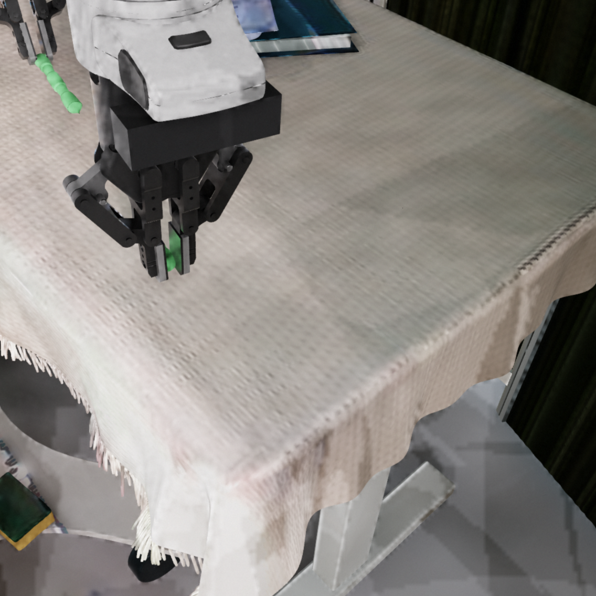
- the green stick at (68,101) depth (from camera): 26.7 inches
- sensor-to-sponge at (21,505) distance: 40.4 inches
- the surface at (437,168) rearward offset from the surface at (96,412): 4.9 inches
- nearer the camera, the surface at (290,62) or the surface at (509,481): the surface at (290,62)
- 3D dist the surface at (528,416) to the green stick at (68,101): 39.8 inches
